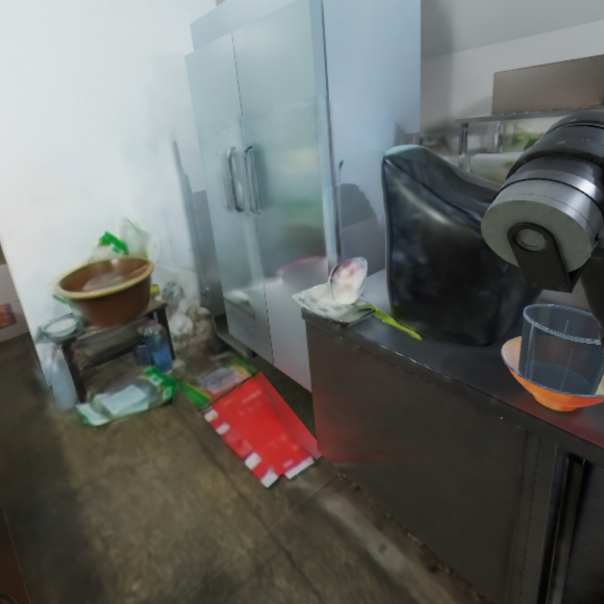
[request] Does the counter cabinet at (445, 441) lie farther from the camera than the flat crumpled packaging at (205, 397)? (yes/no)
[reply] No
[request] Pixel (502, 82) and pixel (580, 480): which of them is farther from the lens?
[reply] Pixel (502, 82)
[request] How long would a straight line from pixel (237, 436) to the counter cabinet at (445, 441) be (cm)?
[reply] 114.0cm
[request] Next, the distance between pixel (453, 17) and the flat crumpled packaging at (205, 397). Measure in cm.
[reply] 215.2cm
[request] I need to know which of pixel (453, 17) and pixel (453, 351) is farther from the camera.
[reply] Pixel (453, 17)
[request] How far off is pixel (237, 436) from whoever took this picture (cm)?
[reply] 195.1cm
